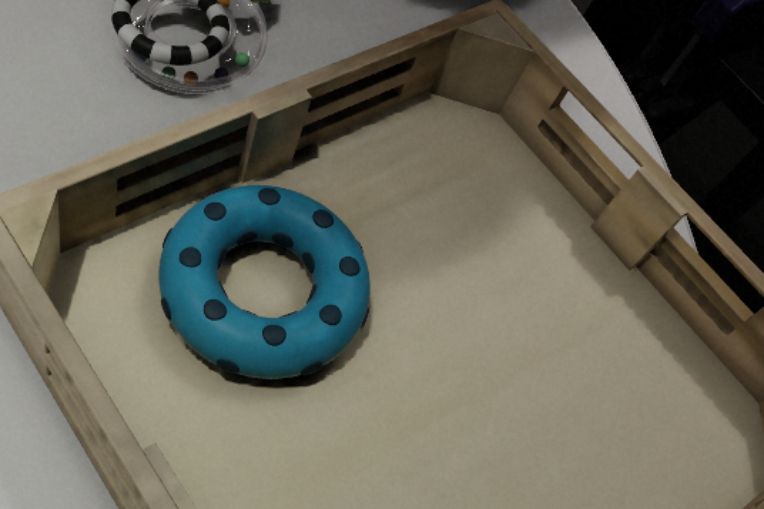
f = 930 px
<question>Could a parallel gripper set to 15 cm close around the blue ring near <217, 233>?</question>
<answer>Yes.</answer>
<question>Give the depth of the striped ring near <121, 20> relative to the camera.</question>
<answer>About 47 cm.</answer>
